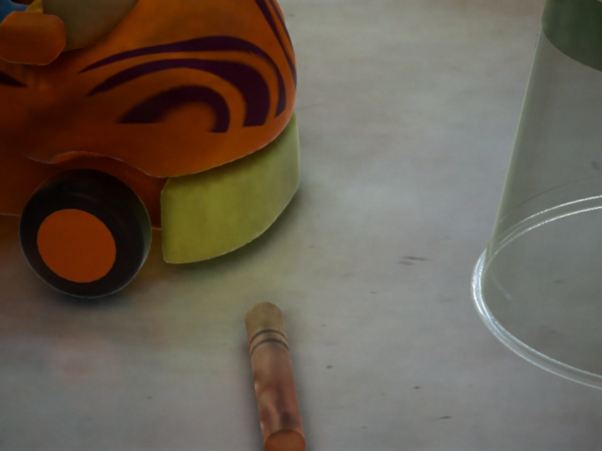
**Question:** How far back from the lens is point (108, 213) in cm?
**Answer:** around 58.6 centimeters

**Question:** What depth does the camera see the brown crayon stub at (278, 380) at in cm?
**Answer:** around 55.0 centimeters

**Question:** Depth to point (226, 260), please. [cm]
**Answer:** around 61.6 centimeters

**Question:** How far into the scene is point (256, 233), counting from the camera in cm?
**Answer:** around 61.7 centimeters

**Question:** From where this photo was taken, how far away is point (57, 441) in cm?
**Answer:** around 54.7 centimeters

